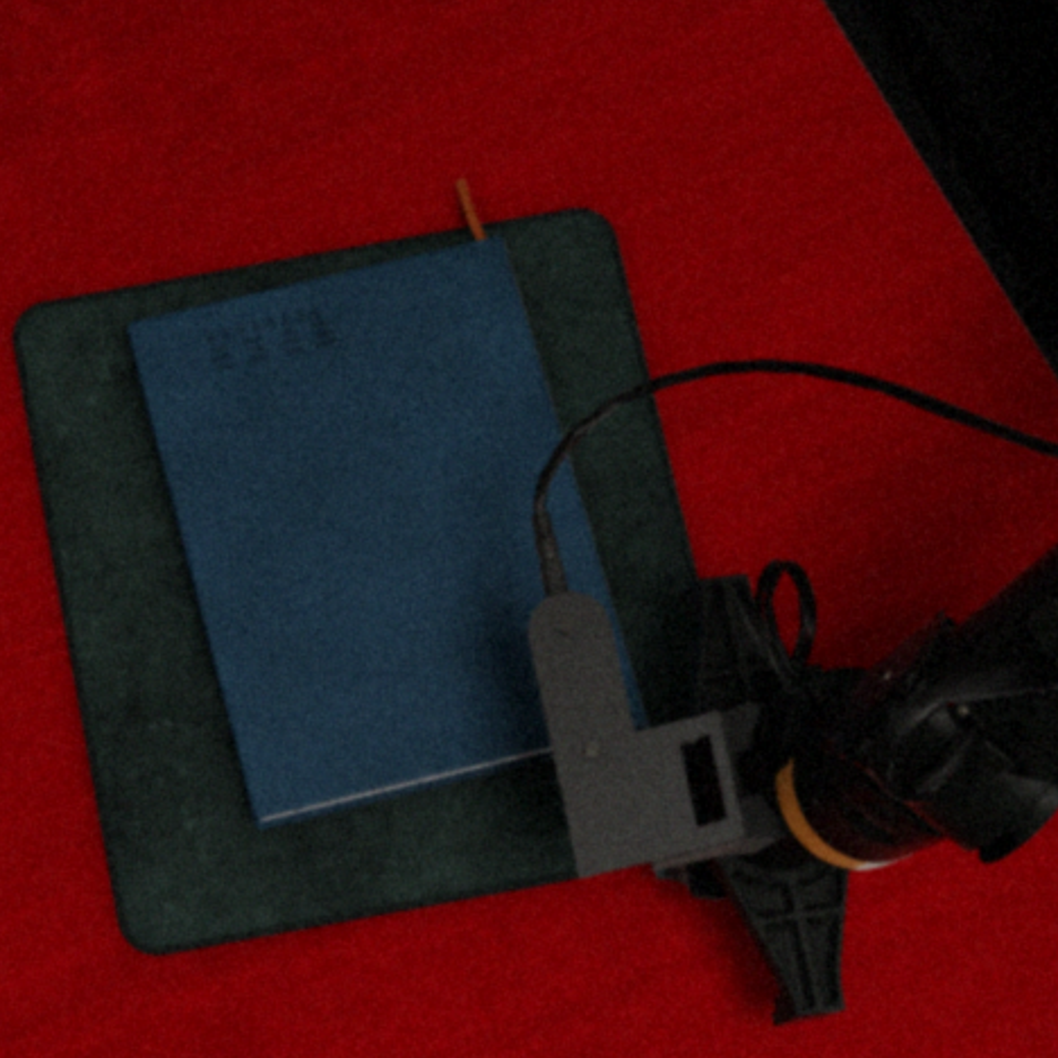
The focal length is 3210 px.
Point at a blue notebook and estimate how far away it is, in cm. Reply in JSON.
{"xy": [331, 643], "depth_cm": 124.6}
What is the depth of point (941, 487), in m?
1.287
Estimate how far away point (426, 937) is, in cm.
124.0
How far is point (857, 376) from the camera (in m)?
1.074
